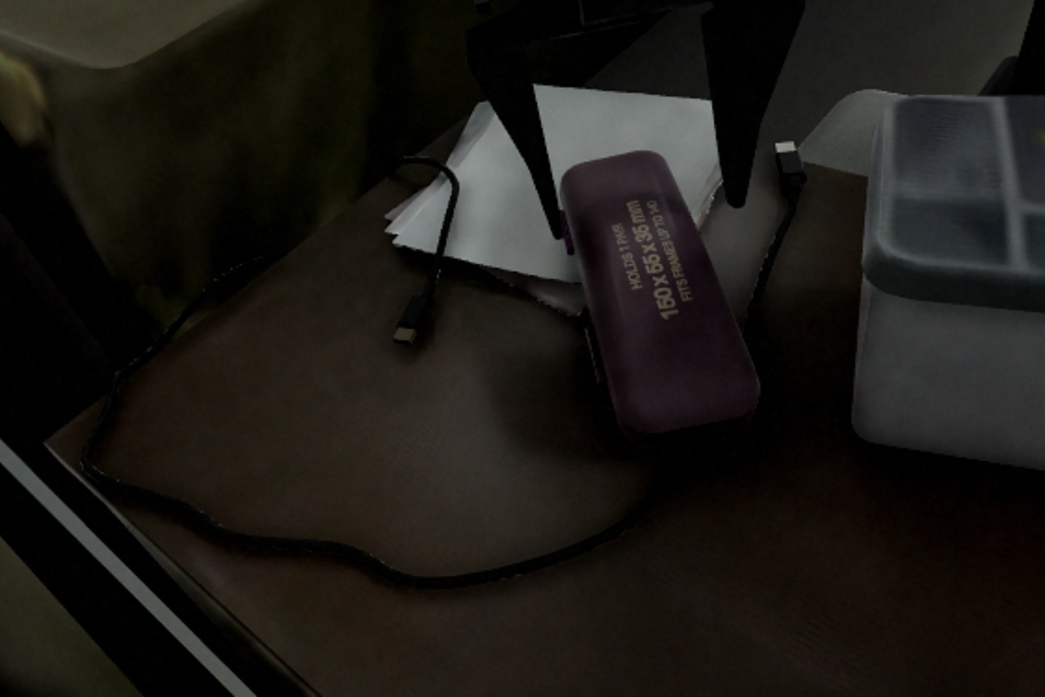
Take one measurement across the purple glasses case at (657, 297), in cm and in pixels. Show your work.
Actual size ≈ 4.7 cm
Edges: (593, 323), (715, 274)
Size in pixels = √((715 - 593)² + (323 - 274)²) = 131 px
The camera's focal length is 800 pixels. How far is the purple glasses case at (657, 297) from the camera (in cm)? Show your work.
Depth = focal length × actual size / size in pixels = 800 × 4.7 / 131 = 28.7 cm
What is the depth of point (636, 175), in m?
0.33
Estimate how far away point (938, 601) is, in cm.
23.1
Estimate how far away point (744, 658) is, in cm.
22.9
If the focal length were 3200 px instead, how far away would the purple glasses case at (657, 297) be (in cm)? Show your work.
Depth = focal length × actual size / size in pixels = 3200 × 4.7 / 131 = 114.8 cm
